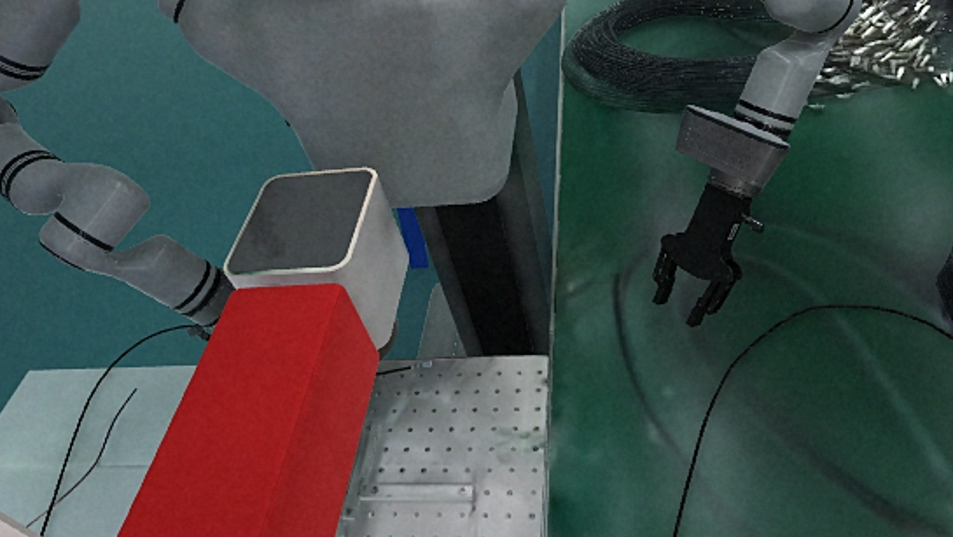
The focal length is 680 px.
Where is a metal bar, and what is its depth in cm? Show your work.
Pixel: (413, 494)
Opposite edges: (360, 492), (473, 492)
Apparent size = 473 - 360 = 113 px
True size ≈ 12.8 cm
Distance from the camera = focal length × true size / apparent size = 680 × 12.8 / 113 = 77.0 cm
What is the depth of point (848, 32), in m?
1.119
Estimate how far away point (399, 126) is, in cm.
64.5
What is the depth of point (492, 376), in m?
0.841
